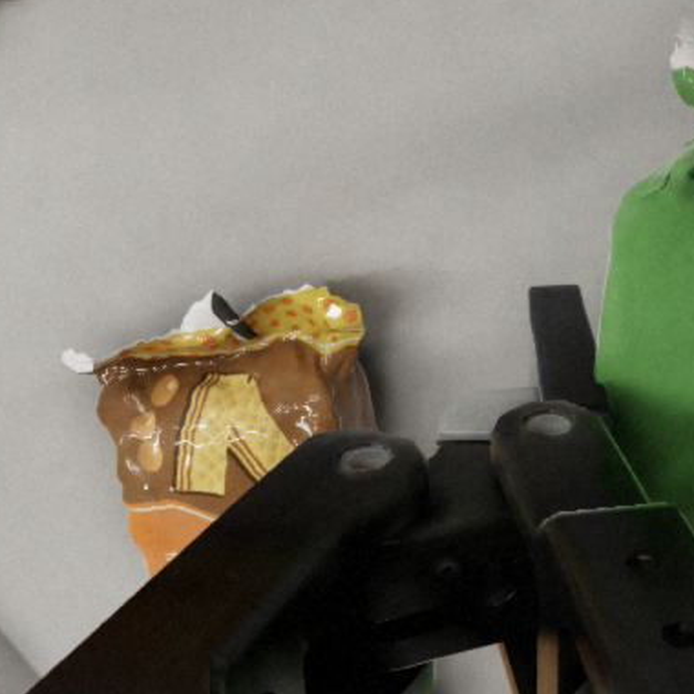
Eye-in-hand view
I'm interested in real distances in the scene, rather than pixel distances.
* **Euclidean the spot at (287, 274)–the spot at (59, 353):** 4.5 cm
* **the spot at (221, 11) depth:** 19.7 cm
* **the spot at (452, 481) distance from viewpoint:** 12.5 cm
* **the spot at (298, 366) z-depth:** 20.5 cm
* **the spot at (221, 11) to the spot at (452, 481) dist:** 10.4 cm
